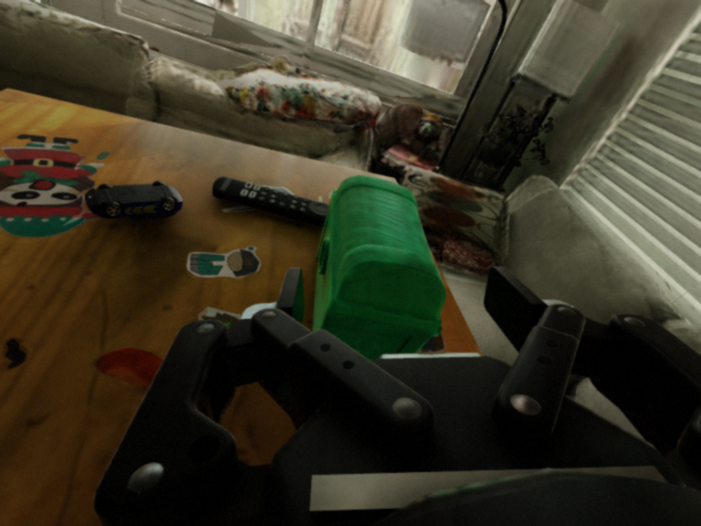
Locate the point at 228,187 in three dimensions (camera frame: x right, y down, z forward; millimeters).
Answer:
(-129, -80, 364)

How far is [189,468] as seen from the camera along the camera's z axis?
0.208 feet

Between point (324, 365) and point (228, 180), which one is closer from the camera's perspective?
point (324, 365)

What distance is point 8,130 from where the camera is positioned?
0.343 metres

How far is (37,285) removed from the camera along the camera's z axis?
23.3cm

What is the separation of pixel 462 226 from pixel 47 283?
1.352 metres

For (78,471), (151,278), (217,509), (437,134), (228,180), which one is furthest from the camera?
(437,134)

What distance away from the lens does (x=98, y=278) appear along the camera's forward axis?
0.822 feet

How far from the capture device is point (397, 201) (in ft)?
0.893

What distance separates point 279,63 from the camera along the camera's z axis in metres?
1.572

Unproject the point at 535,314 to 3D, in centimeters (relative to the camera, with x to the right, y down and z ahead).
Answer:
(6.6, 1.8, 12.3)

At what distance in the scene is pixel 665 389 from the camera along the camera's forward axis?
0.093 m

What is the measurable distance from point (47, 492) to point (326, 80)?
58.90 inches

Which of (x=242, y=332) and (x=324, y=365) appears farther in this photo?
(x=242, y=332)

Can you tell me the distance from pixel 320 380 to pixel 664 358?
0.094 metres

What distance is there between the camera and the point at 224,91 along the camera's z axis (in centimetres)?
132.6

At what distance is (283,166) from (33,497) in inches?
15.58
